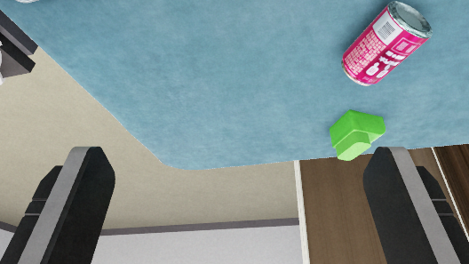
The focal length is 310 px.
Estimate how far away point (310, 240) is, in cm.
117.5
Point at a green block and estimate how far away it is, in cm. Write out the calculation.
Location: (352, 135)
Endpoints: (336, 151), (372, 114)
Span in the image = sqrt((372 - 336)**2 + (151 - 114)**2) = 52 px
Physical span ~ 8.2 cm
Distance from the camera = focal length * physical span / span in the image = 310 * 8.2 / 52 = 48.9 cm
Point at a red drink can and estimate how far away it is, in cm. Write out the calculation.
Location: (390, 43)
Endpoints: (367, 27), (401, 62)
Span in the image = sqrt((401 - 367)**2 + (62 - 27)**2) = 49 px
Physical span ~ 5.1 cm
Distance from the camera = focal length * physical span / span in the image = 310 * 5.1 / 49 = 32.3 cm
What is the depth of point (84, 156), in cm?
8.8
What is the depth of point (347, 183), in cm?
123.7
